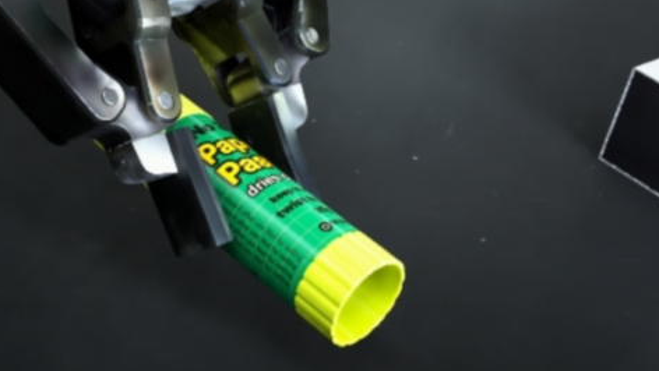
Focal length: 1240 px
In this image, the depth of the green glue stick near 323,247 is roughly 35.0 cm.
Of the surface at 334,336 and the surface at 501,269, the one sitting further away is the surface at 501,269.
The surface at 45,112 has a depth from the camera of 34.7 cm.
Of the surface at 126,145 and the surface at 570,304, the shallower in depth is the surface at 126,145.
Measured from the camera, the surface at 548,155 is 53.5 cm away.
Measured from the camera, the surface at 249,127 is 39.3 cm away.
